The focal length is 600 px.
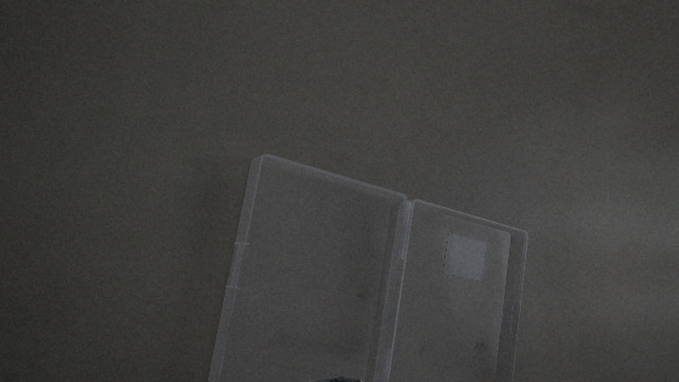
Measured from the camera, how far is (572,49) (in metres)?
0.42

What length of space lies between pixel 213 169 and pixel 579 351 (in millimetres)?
277

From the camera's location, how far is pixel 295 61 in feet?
1.01

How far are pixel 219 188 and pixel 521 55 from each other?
0.23m

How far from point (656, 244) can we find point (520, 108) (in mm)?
168

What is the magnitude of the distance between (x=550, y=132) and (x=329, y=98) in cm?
17.1

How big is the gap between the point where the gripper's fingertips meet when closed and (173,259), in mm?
168

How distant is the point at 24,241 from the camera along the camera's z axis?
0.779 feet

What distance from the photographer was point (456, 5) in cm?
36.8

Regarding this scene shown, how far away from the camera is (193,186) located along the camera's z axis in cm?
27.4

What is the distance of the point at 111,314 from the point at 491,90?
25.7 centimetres

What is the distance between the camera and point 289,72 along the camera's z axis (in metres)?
0.30

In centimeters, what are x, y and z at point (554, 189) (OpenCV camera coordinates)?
(14.4, -0.1, 40.1)

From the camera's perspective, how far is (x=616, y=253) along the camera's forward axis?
16.92 inches

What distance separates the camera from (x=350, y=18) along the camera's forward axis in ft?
1.07

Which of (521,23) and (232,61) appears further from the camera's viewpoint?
(521,23)

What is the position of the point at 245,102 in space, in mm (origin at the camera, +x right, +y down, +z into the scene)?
(-46, -43, 291)

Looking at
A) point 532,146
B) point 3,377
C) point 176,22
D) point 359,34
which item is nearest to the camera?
point 3,377

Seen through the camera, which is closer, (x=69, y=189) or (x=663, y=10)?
(x=69, y=189)

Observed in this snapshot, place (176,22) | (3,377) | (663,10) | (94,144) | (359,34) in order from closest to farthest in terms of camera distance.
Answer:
(3,377)
(94,144)
(176,22)
(359,34)
(663,10)

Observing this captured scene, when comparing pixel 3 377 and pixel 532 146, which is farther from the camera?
pixel 532 146

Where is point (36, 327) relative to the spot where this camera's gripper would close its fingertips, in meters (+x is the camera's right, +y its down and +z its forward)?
(-0.119, 0.010, 0.122)

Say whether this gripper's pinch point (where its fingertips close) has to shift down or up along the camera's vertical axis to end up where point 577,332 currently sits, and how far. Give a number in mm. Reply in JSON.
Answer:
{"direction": "down", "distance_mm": 50}

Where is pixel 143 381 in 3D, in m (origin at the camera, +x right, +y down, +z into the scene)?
(-0.084, 0.081, 0.256)

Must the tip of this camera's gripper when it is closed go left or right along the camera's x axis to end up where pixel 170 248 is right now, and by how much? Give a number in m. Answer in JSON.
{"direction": "left", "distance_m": 0.074}

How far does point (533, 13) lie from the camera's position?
404mm

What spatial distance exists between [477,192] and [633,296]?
0.17 m
